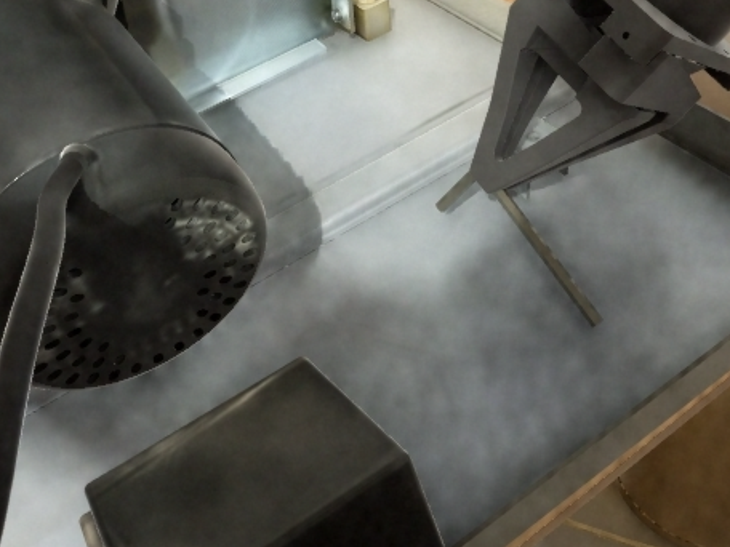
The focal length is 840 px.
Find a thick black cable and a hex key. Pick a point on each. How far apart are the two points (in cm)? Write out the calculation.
Thick black cable: pixel (45, 239), depth ≈ 19.8 cm
Hex key: pixel (527, 226), depth ≈ 34.8 cm
Gap across the image ≈ 15.0 cm
Depth gap = 34.8 − 19.8 = 15.0 cm
Total distance = √(gap across the image² + depth gap²) = √(15.0² + 15.0²) = 21.2 cm
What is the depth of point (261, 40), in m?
0.48
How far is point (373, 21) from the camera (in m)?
0.50
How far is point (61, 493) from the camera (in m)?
0.31
